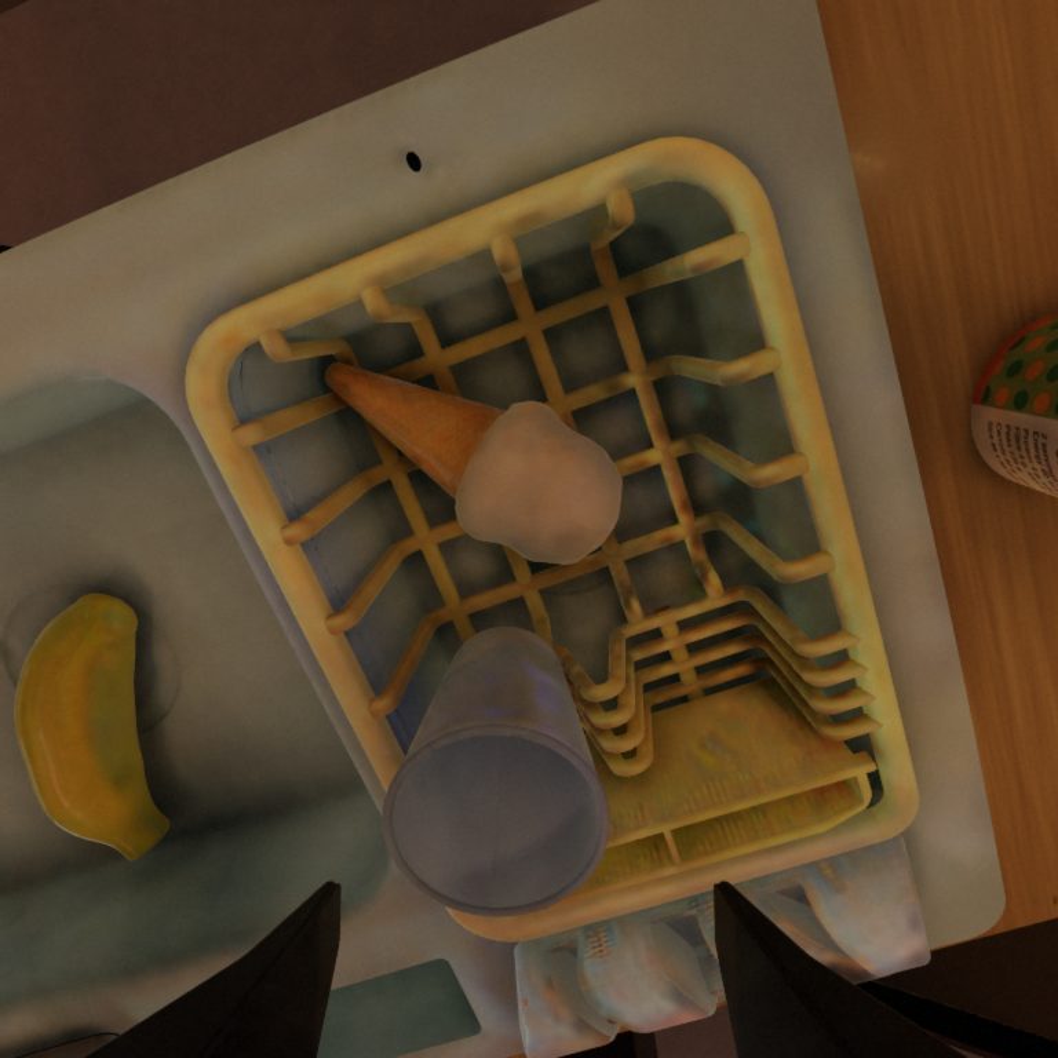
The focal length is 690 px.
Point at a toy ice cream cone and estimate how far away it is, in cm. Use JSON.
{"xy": [500, 460], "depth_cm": 17.2}
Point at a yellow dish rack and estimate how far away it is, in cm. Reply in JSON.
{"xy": [677, 766], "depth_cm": 19.9}
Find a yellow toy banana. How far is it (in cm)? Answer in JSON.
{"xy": [73, 650], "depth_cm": 22.0}
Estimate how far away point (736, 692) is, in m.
0.215
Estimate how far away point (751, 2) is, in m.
0.137
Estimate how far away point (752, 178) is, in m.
0.140
